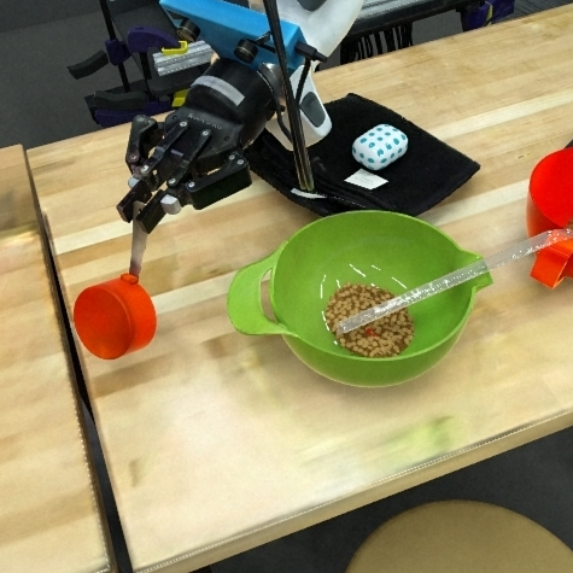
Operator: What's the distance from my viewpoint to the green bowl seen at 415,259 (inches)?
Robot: 29.2
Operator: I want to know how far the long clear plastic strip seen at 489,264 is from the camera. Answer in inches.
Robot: 26.2
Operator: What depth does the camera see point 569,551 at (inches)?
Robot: 35.6
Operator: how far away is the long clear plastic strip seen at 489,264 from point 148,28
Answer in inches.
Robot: 27.1
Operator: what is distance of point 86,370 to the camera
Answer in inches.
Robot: 28.4
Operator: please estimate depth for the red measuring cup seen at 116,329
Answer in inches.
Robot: 25.6
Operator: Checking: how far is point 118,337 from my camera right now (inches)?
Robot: 25.6
